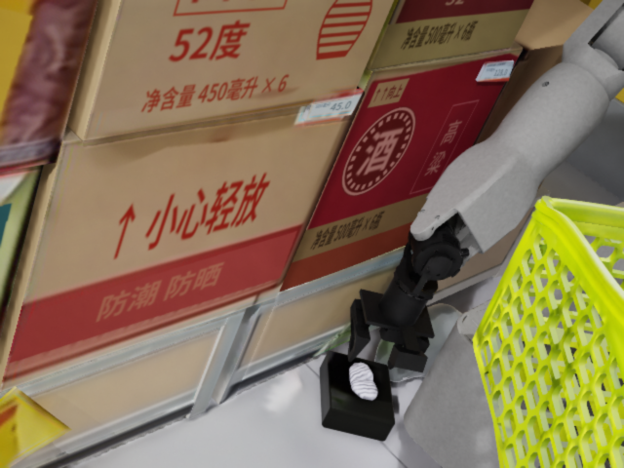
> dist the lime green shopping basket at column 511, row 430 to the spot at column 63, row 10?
53.0 centimeters
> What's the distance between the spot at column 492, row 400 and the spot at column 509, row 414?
3.1 centimeters
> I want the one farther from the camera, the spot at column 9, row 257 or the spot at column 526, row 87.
the spot at column 526, row 87
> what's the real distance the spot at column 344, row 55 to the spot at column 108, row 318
37.9 centimeters
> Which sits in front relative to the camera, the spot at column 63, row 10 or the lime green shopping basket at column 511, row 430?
the spot at column 63, row 10
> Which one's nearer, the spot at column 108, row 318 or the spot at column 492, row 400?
the spot at column 492, row 400
